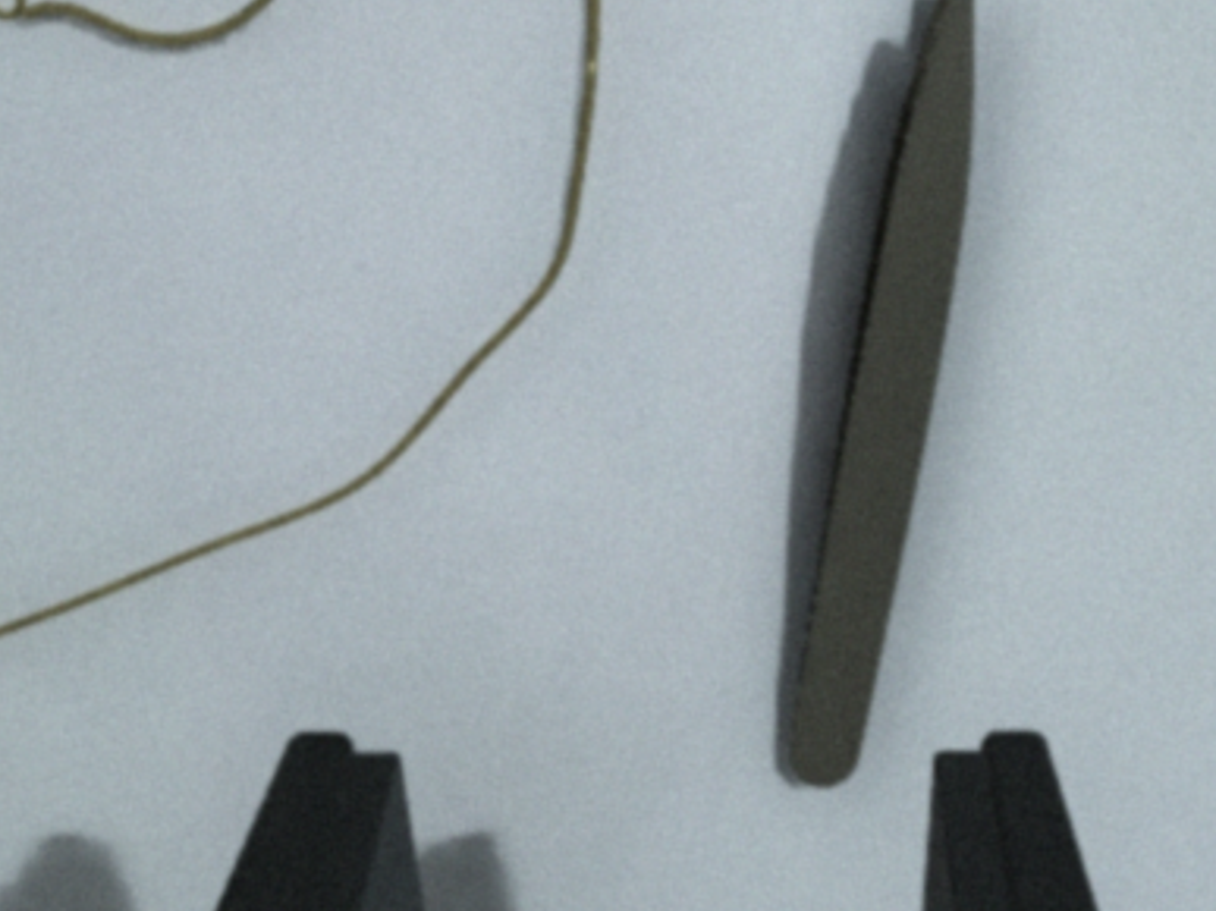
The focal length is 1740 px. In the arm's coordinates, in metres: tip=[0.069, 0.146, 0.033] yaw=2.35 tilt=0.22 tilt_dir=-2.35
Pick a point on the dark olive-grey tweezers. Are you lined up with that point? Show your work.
Dark olive-grey tweezers: at (840, 670)
Where the gripper would land: (703, 494)
Gap right in the image ≈ 0.014 m
Gap up in the image ≈ -0.018 m
Image right, in the arm's axes = (cos(yaw), sin(yaw)) = (cos(2.35), sin(2.35)) = (-0.703, 0.711)
Image up, in the arm's axes = (-sin(yaw), cos(yaw)) = (-0.711, -0.703)
Move = gap right × image right + gap up × image up = 0.014 × (-0.703, 0.711) + (-0.018) × (-0.711, -0.703) = (0.003, 0.023) m
Target = tip + move = (0.069, 0.146) + (0.003, 0.023) = (0.072, 0.169) m
Length of the move = √(0.003² + 0.023²) = 0.023 m
Lined up (within 0.02 m)? 0.023 ≥ 0.02, so no
